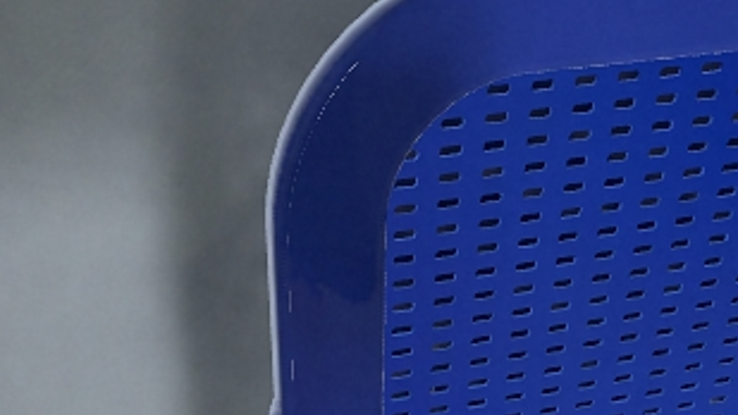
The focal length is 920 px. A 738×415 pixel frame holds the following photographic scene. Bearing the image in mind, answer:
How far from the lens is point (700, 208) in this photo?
11.09 inches

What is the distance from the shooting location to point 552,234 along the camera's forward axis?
270mm

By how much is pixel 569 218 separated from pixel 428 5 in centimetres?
16.0

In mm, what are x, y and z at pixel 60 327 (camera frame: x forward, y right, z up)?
(243, -84, -33)

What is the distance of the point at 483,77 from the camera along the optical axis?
0.126 m

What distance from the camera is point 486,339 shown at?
0.287 metres

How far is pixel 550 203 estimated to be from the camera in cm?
26.5

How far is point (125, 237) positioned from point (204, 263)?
0.023m

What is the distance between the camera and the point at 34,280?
0.235 meters

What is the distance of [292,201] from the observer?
126mm

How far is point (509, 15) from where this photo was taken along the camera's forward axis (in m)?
0.124

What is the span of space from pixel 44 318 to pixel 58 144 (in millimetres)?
50

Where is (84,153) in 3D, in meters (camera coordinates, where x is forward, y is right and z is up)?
(0.225, -0.072, 0.013)

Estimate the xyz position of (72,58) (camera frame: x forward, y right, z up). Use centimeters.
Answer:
(21.5, -7.1, 3.6)

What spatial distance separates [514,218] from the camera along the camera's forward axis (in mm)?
264
